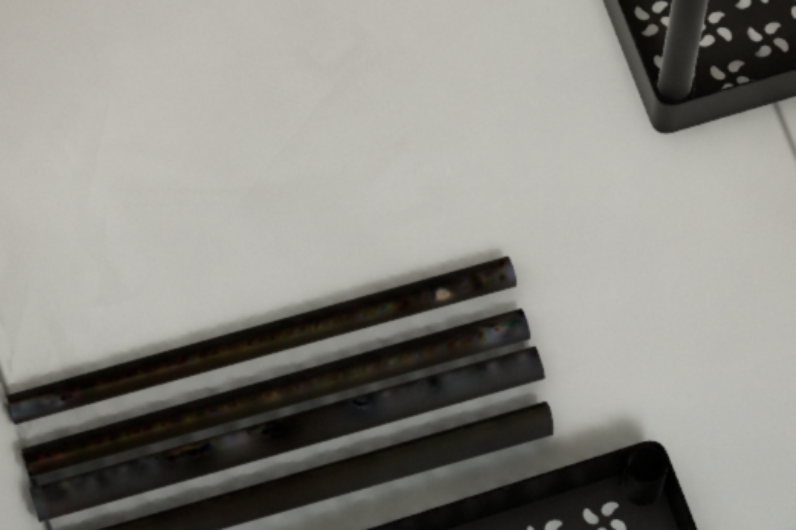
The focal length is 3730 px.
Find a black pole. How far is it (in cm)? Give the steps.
Location: (248, 446)
Opposite edges: (33, 505), (542, 362)
Span in the image = sqrt((542 - 33)^2 + (505 - 362)^2) = 529 px
True span: about 28.1 cm
Distance = focal length * true span / span in the image = 3730 * 28.1 / 529 = 198.1 cm
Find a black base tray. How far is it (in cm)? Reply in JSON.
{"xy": [673, 115], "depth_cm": 204.4}
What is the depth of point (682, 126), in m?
2.062
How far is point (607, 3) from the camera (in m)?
2.089
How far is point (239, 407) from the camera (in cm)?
199.0
